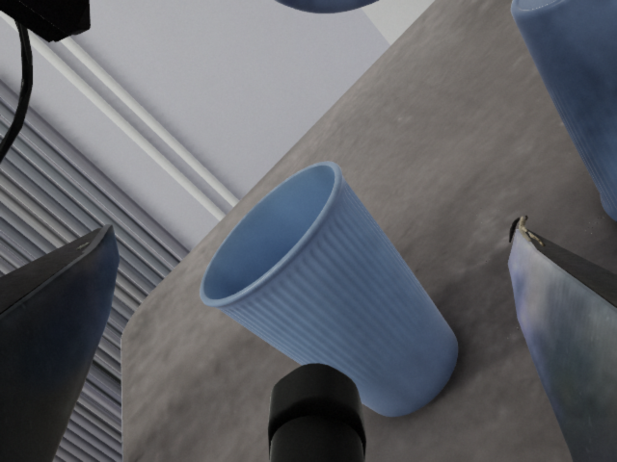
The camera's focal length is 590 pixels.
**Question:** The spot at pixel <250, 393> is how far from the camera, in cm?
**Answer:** Approx. 39.1cm

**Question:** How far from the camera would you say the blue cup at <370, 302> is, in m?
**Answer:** Approx. 0.241m

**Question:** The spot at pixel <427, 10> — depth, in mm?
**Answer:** Approx. 769mm

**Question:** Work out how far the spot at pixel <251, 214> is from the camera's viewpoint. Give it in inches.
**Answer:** Approx. 11.6in

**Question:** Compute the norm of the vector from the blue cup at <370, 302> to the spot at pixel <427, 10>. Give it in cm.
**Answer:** Approx. 63.0cm

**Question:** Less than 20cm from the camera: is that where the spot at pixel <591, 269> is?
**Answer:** Yes

